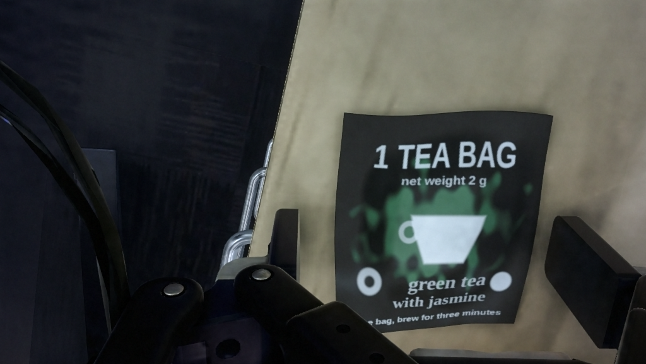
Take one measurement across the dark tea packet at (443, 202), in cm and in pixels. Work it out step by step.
True size ≈ 7.2 cm
Edge pixels: (443, 113), (443, 326)
Size in pixels = 326 - 113 = 213 px
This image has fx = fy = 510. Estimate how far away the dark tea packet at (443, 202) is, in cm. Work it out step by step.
Depth = focal length × true size / size in pixels = 510 × 7.2 / 213 = 17.2 cm
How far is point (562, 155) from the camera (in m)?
0.16
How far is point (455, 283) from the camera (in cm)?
16.6
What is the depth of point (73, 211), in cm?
109.2
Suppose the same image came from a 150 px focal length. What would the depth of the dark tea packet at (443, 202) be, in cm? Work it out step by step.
Depth = focal length × true size / size in pixels = 150 × 7.2 / 213 = 5.1 cm
